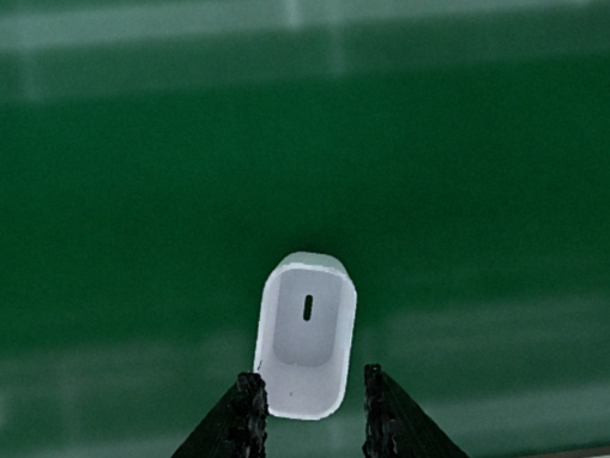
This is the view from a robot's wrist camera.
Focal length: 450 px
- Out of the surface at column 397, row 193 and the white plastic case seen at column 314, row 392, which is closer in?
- The white plastic case seen at column 314, row 392
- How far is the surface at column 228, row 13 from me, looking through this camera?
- 17 cm
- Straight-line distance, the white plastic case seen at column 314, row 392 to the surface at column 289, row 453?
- 4 cm
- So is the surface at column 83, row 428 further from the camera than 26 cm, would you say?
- No
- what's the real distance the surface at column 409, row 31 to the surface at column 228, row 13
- 7 cm
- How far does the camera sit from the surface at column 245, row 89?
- 17 cm
